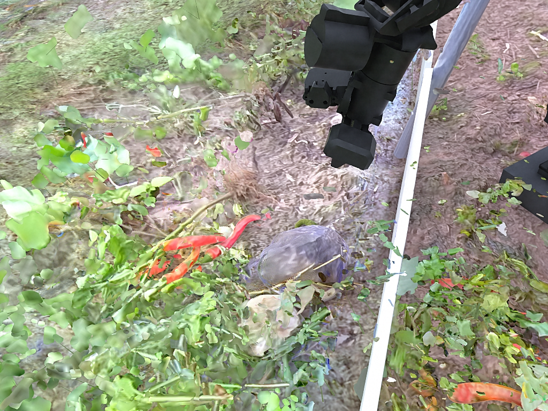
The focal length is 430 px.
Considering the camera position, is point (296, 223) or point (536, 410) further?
point (296, 223)

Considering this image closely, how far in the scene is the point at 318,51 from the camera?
0.478m

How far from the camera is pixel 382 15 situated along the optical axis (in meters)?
0.464

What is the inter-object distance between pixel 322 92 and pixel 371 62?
2.64 inches

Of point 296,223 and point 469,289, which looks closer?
point 469,289

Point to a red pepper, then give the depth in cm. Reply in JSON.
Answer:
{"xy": [193, 239], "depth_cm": 76.2}

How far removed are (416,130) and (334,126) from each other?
0.491ft

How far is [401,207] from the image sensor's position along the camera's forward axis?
52.8cm

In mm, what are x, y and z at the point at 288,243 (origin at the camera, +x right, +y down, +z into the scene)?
(23, 59, 660)

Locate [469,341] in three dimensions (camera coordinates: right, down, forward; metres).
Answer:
(0.244, 0.170, 0.537)

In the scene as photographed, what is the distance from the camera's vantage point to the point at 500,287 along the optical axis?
24.14 inches

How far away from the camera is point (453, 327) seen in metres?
0.546

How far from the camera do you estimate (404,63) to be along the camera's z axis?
507 mm

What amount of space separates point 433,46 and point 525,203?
0.432 meters

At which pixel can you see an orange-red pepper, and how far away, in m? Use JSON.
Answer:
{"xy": [186, 266], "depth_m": 0.745}

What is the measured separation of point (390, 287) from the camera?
45.4cm

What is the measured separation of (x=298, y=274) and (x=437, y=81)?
16.19 inches

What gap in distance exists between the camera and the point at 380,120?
567 millimetres

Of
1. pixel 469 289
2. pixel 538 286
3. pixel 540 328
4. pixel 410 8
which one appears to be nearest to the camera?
pixel 410 8
